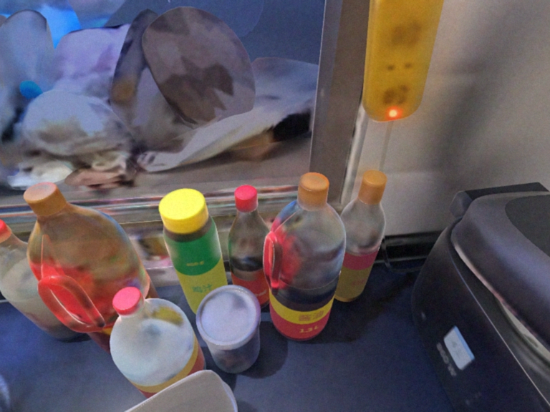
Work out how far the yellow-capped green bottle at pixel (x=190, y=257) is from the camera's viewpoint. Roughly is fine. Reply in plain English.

Relative to the camera, the yellow-capped green bottle at pixel (x=190, y=257) sits at a depth of 16 in.

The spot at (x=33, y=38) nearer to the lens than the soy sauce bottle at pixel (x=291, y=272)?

no

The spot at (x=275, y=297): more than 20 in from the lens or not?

no

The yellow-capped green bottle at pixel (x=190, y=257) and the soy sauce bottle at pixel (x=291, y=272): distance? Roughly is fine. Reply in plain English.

The soy sauce bottle at pixel (x=291, y=272) lies at a distance from the yellow-capped green bottle at pixel (x=190, y=257) of about 5 in.

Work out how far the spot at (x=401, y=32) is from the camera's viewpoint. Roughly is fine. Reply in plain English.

The spot at (x=401, y=32) is at a depth of 12 in.

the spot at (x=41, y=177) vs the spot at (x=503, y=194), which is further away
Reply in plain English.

From the camera's viewpoint, the farther of the spot at (x=41, y=177) and the spot at (x=503, y=194) is the spot at (x=41, y=177).

